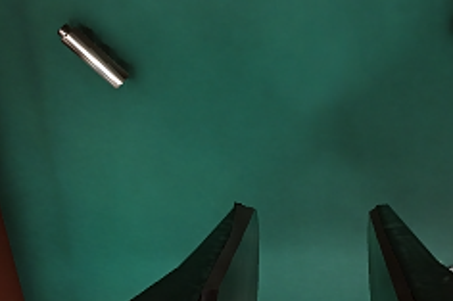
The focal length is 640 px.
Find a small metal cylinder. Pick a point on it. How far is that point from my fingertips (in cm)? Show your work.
Where the fingertips would meet: at (309, 201), depth ≈ 14.3 cm
Small metal cylinder: at (108, 68), depth ≈ 17.5 cm
Forward = object depth − fingertip depth = 17.5 − 14.3 = 3.2 cm
Right of the fingertips ≈ -5.5 cm
Down from the fingertips ≈ -3.4 cm
Straight-line distance = √(forward² + right² + down²) = √(3.2² + (-5.5)² + (-3.4)²) = 7.2 cm
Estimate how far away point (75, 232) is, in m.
0.221
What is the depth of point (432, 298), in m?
0.092
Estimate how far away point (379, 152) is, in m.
0.187
